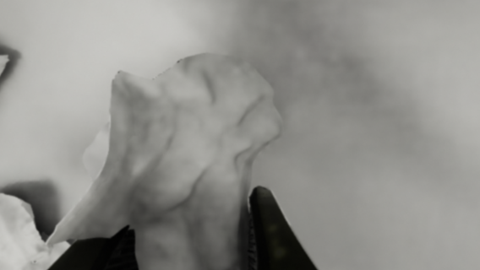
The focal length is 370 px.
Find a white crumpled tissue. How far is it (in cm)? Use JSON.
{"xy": [153, 184], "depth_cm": 8.1}
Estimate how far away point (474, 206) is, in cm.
15.1
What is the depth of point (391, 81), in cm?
13.8
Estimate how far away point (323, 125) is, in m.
0.142
